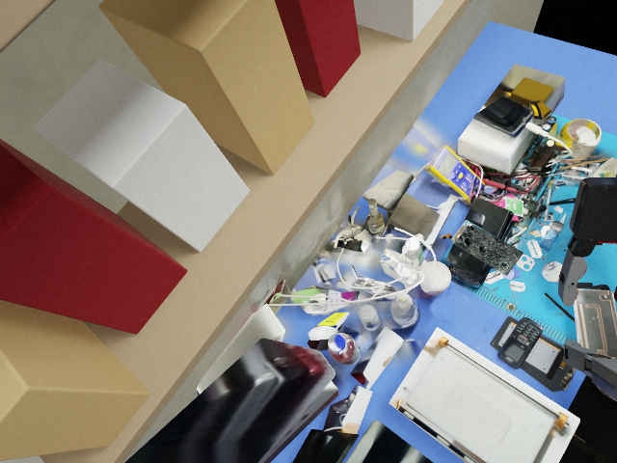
The depth at the surface at x=530, y=188 is 985 millimeters.
The dark grey rectangular slab located at x=408, y=221 has a depth from the camera of 1010 millimeters.
Of the shattered phone screen located at x=503, y=262 and the surface at x=447, y=412, the more distant from the viewpoint is the shattered phone screen located at x=503, y=262.
The direct distance between the surface at x=432, y=226 and the shattered phone screen located at x=503, y=262 works out to 191 millimeters.
Comparing the surface at x=170, y=443 and the repair mat located at x=553, y=318, the smaller distance from the camera belongs to the surface at x=170, y=443.
Between the surface at x=432, y=226 and the surface at x=597, y=240, the more distant from the lens is the surface at x=432, y=226.
The distance of the clear bottle located at x=398, y=305 from the surface at x=324, y=333 is about 170 millimeters.
The distance separating the repair mat located at x=553, y=318 and the surface at x=447, y=412 is roughly 343 millimeters.
